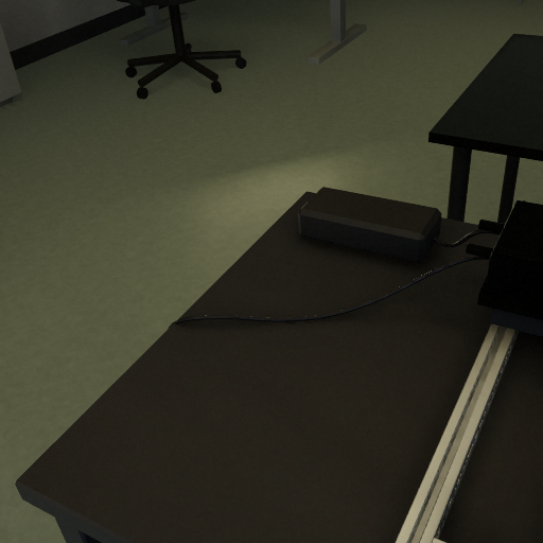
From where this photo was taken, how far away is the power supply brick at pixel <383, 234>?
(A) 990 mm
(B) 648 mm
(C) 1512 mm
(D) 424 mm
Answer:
B
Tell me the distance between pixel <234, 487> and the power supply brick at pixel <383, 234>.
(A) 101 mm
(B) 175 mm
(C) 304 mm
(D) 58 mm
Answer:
C
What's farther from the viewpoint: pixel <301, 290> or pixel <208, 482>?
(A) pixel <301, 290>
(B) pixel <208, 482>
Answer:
A
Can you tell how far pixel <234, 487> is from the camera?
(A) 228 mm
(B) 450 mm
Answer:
B
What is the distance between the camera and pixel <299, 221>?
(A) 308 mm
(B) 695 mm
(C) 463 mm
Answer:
B
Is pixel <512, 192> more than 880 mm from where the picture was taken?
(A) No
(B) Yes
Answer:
B
